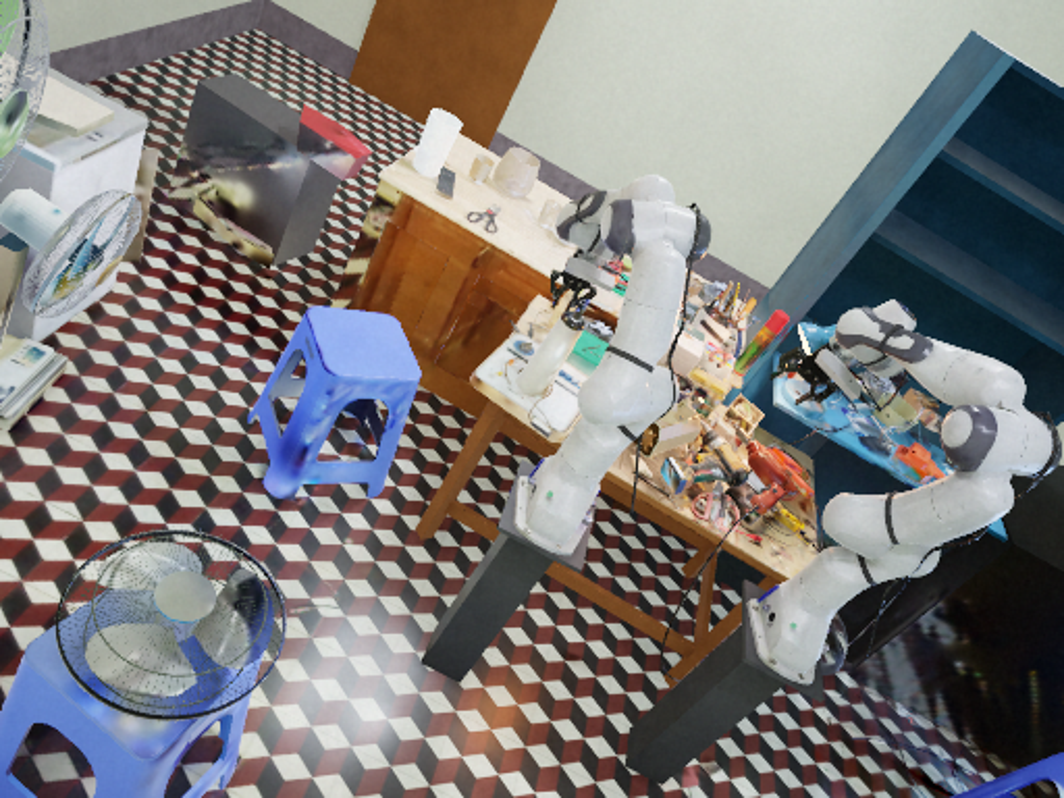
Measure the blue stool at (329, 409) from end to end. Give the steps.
Actual size ≈ 49.9 cm
Edge pixels: (305, 483), (362, 311)
Apparent size = √((362 − 305)² + (483 − 311)²) = 181 px
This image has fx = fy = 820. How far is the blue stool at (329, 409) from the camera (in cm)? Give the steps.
Depth = focal length × actual size / apparent size = 820 × 49.9 / 181 = 226.1 cm
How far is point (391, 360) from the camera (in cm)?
219.4
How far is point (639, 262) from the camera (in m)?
1.54
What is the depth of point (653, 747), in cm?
206.4
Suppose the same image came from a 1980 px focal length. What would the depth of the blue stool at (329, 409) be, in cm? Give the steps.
Depth = focal length × actual size / apparent size = 1980 × 49.9 / 181 = 545.9 cm
